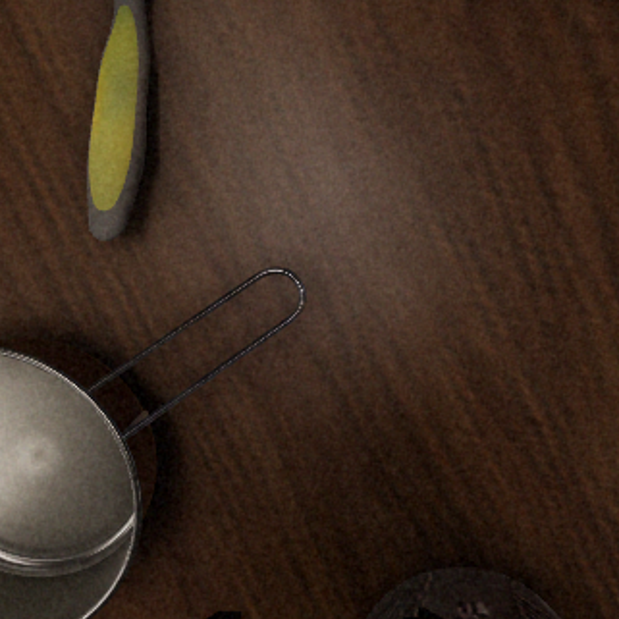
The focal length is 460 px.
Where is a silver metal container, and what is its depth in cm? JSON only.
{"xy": [45, 463], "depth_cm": 17.1}
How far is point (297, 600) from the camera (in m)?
0.177
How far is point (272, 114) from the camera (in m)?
0.158
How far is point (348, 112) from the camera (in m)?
0.158
